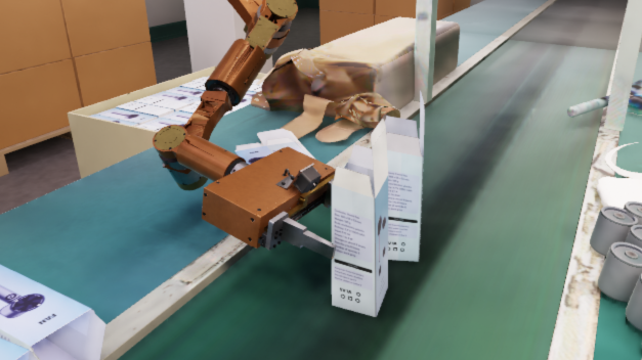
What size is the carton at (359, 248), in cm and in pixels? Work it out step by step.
Real span ≈ 19.3 cm
Endpoints: (359, 146), (359, 312)
Span in pixels = 312 - 146 = 166 px
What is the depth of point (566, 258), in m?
0.74
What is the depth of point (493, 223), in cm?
82.6
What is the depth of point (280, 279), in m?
0.69
